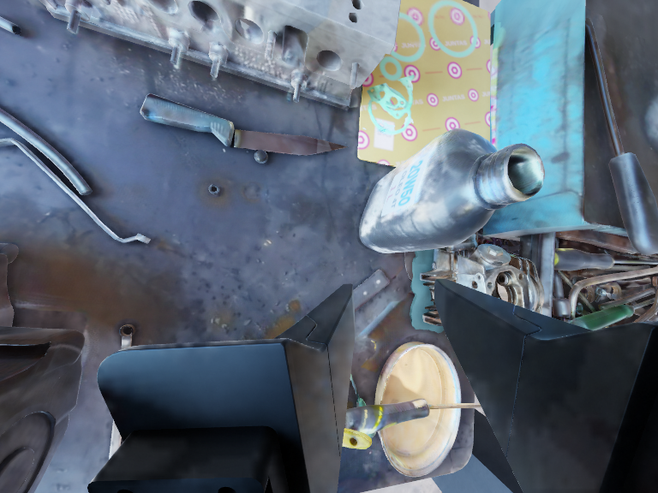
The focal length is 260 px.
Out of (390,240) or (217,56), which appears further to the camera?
(217,56)

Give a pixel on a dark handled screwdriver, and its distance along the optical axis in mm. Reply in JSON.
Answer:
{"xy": [589, 259], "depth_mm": 371}

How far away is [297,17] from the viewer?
0.801 feet

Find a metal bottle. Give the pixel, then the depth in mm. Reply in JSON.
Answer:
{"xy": [441, 187], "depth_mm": 194}

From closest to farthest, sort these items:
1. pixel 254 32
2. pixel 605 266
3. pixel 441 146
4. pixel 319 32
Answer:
1. pixel 441 146
2. pixel 319 32
3. pixel 254 32
4. pixel 605 266

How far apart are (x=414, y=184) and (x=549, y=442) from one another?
209mm

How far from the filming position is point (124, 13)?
29.1 centimetres

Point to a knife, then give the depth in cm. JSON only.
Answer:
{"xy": [171, 110], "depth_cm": 31.2}

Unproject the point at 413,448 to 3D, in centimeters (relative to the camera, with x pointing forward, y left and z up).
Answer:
(36.3, -12.3, -28.5)

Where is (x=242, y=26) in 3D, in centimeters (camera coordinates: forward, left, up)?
(27.9, 8.4, 22.6)

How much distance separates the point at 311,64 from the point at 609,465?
357 mm

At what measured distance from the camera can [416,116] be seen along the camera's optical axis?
0.39 metres

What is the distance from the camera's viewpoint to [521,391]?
0.06 metres

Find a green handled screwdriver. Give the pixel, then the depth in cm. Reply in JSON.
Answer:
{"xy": [605, 314], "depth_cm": 37.1}

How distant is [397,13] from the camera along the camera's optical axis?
0.26 m

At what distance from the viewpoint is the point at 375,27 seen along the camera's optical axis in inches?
9.80

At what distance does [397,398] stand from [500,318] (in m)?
0.36

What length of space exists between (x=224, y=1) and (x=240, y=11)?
14 millimetres

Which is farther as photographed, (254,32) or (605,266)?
(605,266)

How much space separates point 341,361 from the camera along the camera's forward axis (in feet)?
0.24

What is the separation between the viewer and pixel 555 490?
49 mm
